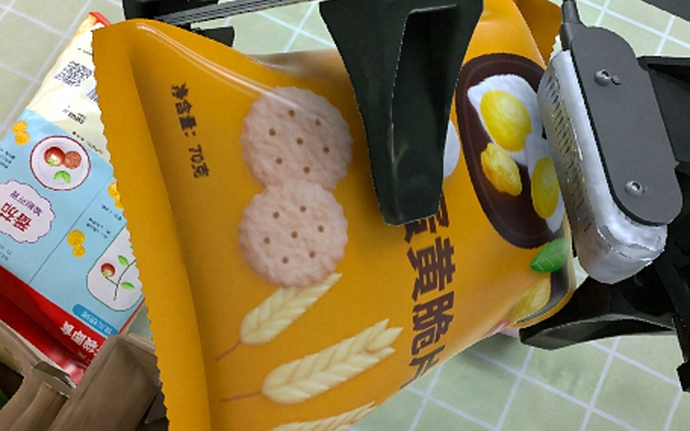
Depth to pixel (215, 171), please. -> It's about 13.0 inches away.
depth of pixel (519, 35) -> The depth is 16.3 inches.
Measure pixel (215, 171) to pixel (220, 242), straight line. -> Around 0.9 inches, point to point.
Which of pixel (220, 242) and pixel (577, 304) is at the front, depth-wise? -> The nearer one is pixel (220, 242).
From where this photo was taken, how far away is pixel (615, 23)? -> Roughly 30.8 inches from the viewpoint.
